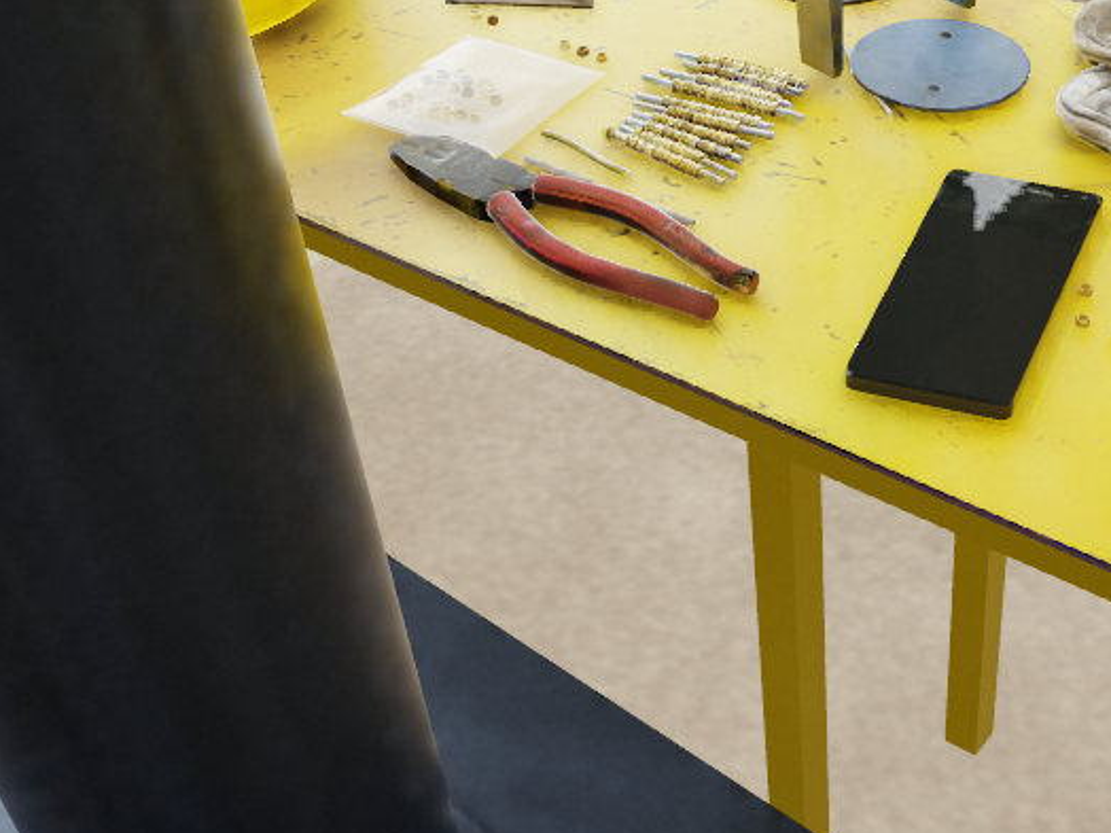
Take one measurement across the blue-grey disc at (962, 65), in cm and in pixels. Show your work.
Physical size: about 8.7 cm
Endpoints: (850, 65), (1029, 65)
Apparent size = 1029 - 850 = 179 px
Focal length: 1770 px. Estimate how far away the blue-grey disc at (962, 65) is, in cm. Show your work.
Depth = focal length * physical size / apparent size = 1770 * 8.7 / 179 = 86.0 cm
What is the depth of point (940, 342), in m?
0.70
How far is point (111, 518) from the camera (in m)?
0.51
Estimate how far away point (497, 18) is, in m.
0.91
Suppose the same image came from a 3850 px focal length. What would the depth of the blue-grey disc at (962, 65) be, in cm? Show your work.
Depth = focal length * physical size / apparent size = 3850 * 8.7 / 179 = 187.1 cm
